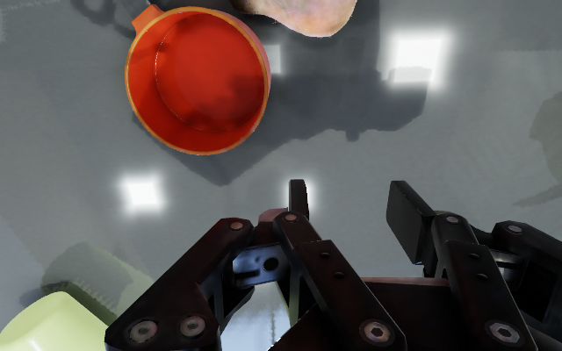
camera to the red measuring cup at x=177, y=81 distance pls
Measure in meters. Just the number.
0.208
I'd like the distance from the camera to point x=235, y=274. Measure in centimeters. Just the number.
11.6
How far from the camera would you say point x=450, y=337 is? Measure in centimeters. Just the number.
7.7
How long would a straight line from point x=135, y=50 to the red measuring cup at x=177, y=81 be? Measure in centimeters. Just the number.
3.6
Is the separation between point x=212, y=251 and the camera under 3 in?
no
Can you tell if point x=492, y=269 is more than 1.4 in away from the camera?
yes
